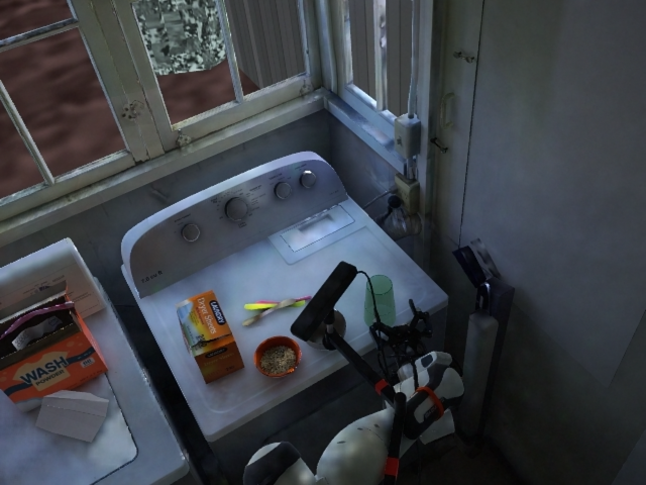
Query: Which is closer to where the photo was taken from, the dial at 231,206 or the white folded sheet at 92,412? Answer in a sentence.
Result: That would be the white folded sheet.
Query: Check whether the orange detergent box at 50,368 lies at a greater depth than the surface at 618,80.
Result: Yep
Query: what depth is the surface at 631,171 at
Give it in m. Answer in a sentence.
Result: I'd estimate 1.14 meters.
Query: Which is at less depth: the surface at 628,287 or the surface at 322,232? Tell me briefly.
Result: The surface at 628,287, I think.
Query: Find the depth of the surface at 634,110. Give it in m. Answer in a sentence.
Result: I'd estimate 1.08 meters.
